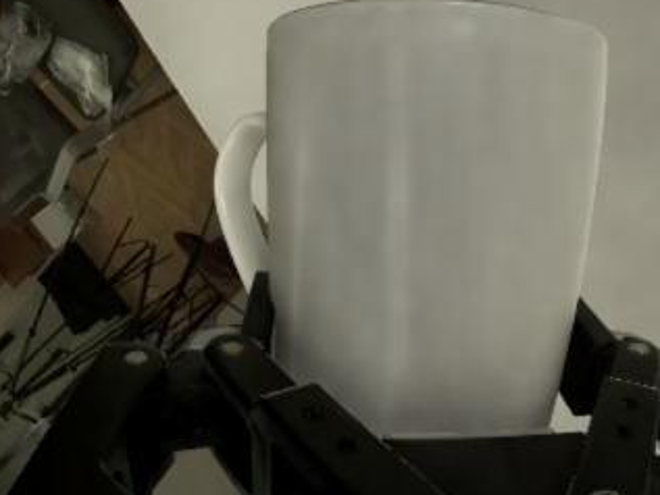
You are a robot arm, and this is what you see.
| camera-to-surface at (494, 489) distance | 8.4 cm |
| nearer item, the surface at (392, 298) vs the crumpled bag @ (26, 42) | the surface at (392, 298) |
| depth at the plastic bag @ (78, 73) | 126.5 cm |
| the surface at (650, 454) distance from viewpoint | 8.1 cm |
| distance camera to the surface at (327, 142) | 11.3 cm |
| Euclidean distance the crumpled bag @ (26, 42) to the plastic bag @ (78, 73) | 14.9 cm |
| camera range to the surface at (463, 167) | 10.5 cm |
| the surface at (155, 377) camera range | 10.6 cm |
